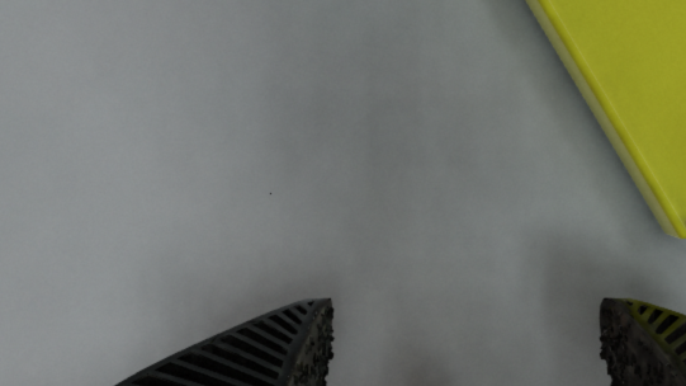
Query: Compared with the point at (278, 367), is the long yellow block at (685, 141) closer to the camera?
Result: No.
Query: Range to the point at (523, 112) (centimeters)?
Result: Around 24.6 centimeters.
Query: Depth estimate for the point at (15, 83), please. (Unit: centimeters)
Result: Around 24.9 centimeters.
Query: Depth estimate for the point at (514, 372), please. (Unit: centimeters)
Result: Around 24.9 centimeters.
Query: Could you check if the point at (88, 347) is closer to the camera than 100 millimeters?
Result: No.
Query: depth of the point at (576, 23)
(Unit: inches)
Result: Around 9.0 inches.
